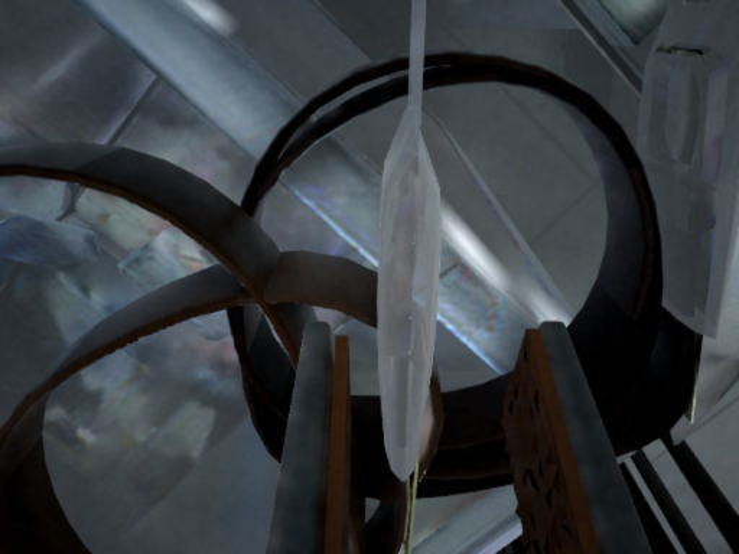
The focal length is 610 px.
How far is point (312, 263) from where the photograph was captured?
178mm

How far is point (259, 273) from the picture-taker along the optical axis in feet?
0.529

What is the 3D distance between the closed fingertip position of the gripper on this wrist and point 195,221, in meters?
0.079

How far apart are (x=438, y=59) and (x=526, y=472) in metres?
0.115

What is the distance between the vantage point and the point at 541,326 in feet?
0.308

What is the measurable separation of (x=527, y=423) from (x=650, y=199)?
11.5cm

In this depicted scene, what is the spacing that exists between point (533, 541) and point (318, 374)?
0.130 feet

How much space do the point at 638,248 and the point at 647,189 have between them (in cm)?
2.1

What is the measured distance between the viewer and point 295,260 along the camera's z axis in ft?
0.585

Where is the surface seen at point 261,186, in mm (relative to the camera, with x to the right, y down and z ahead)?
(-32, -27, 180)

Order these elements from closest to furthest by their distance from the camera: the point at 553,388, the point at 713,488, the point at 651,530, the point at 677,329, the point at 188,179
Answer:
the point at 553,388, the point at 188,179, the point at 677,329, the point at 651,530, the point at 713,488

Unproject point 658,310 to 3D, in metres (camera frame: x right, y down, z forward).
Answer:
(0.092, 0.011, 0.193)

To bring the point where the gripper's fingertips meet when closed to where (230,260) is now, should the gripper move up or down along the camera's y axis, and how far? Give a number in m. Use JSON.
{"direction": "up", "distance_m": 0.021}

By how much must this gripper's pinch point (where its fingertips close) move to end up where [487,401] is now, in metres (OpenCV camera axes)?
(0.034, 0.031, 0.127)

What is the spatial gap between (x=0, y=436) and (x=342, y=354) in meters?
0.136

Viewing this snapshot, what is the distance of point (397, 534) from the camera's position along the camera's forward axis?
187 mm

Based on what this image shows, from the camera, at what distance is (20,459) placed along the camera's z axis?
0.199 meters

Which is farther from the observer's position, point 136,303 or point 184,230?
point 136,303

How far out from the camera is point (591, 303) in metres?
0.223

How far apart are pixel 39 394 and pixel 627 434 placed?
19.3 centimetres

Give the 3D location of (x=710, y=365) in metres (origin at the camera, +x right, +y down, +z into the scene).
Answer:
(0.132, 0.034, 0.235)

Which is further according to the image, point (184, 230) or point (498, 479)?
point (498, 479)

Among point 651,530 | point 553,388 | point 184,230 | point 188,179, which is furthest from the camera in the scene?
point 651,530

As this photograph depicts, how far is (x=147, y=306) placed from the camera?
177 millimetres

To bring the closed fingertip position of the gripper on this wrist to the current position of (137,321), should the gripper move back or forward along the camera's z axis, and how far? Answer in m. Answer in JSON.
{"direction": "forward", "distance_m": 0.064}

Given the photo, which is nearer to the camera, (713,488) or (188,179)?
(188,179)

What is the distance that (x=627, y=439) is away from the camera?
0.217 meters
